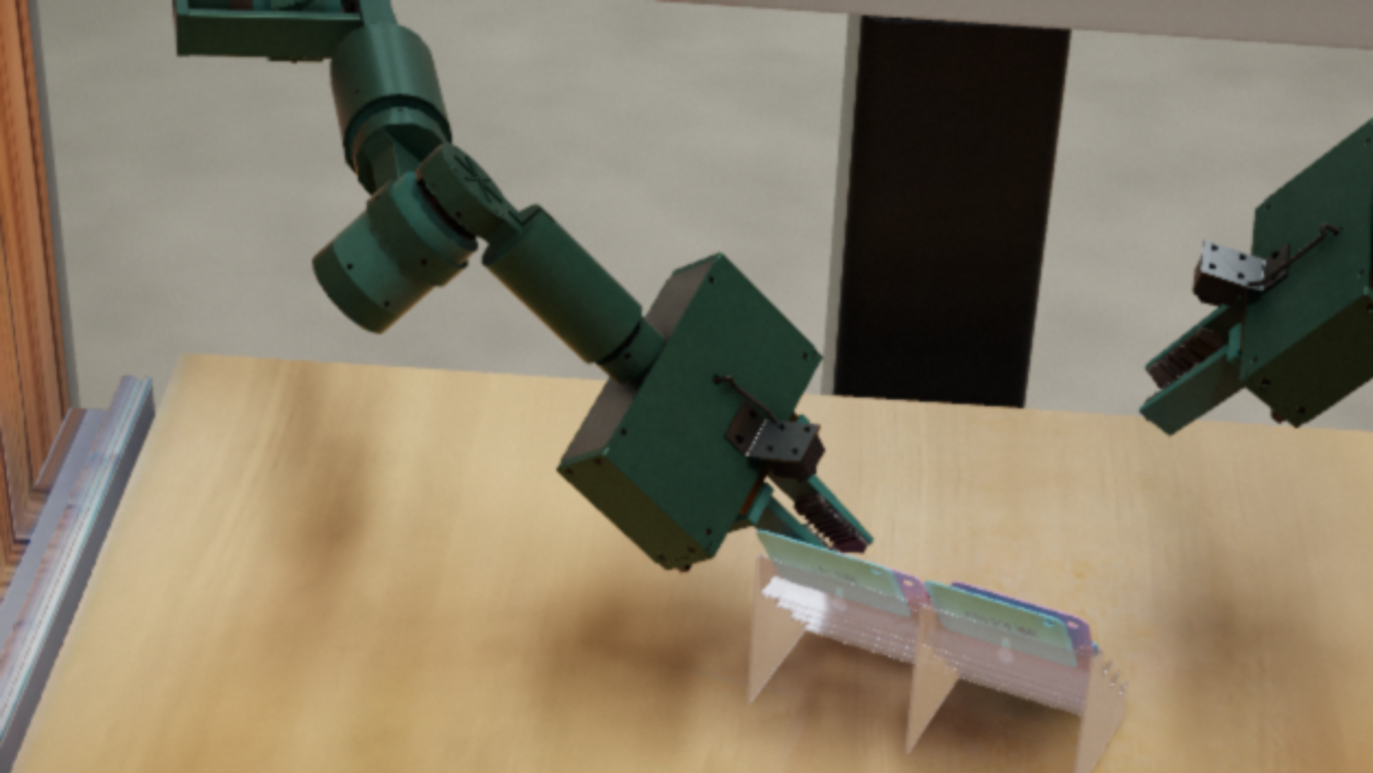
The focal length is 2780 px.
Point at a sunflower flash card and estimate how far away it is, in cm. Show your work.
Position in the image: (950, 605)
Edges: (927, 593), (1069, 635)
Size in pixels = √((1069 - 927)² + (635 - 593)²) = 148 px
Physical size ≈ 8.1 cm
Depth = focal length · physical size / size in pixels = 2780 · 8.1 / 148 = 152.1 cm
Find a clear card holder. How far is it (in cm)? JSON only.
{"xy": [848, 619], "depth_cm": 155.3}
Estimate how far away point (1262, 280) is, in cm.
145.9
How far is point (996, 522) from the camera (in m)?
1.779
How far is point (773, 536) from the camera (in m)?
1.504
